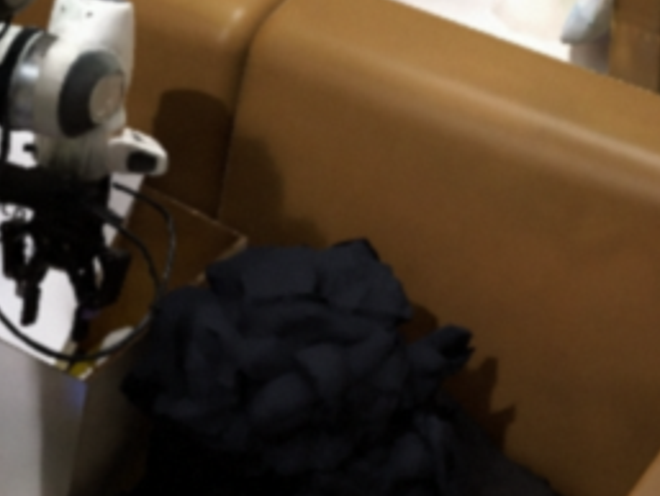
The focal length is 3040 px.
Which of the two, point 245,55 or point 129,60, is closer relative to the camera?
point 129,60

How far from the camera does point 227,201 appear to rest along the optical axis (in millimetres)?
3234

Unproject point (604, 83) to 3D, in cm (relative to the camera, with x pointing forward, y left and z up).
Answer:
(310.7, -28.2, 16.8)

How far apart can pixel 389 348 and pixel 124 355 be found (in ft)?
0.91

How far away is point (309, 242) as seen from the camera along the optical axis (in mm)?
3185

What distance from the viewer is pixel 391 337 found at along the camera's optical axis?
2.94 metres

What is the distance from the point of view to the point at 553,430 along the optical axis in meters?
3.09

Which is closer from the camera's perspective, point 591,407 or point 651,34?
point 591,407

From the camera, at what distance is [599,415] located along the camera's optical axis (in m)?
3.06

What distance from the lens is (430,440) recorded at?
9.706 ft

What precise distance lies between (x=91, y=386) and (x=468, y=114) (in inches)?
18.64

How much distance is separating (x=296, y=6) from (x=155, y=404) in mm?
486

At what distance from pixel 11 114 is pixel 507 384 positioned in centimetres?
59.5

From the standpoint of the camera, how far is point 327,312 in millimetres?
2927

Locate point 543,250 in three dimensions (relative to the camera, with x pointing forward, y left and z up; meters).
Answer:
(3.058, -0.215, -0.003)

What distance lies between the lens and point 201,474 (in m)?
3.05
